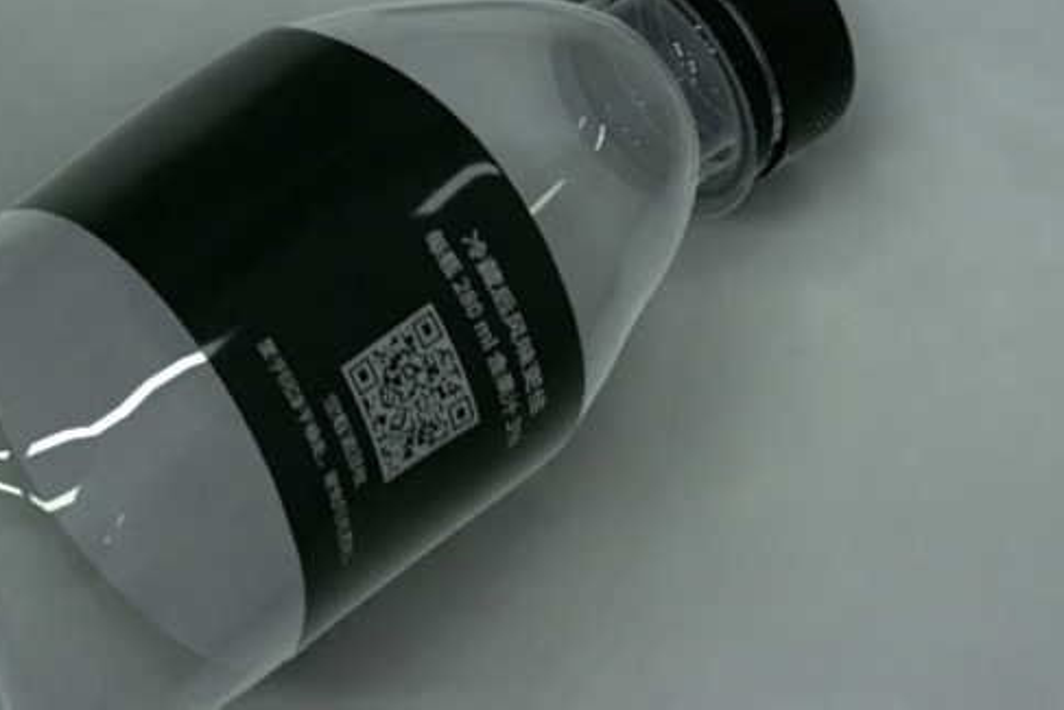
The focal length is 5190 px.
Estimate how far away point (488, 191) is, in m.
0.575
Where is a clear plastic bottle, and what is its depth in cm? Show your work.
Location: (184, 499)
Edge pixels: (137, 110), (450, 533)
Span in the image = sqrt((450 - 137)**2 + (533 - 110)**2) = 526 px
Real span ~ 5.9 cm
Depth = focal length * real span / span in the image = 5190 * 5.9 / 526 = 58.2 cm
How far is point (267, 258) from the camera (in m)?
0.564
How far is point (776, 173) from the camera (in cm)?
64.2
